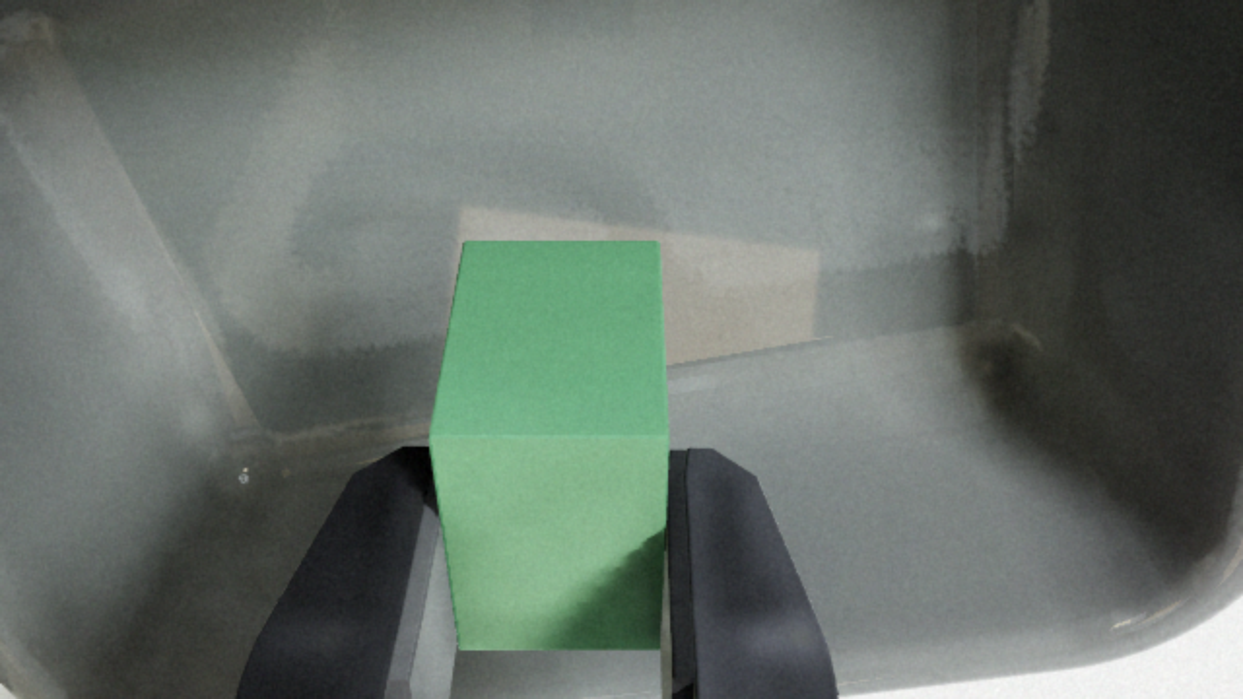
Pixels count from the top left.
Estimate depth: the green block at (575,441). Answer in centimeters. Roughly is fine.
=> approx. 13 cm
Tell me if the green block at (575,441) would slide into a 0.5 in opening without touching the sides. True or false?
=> false
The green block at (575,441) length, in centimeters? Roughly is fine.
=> approx. 5 cm
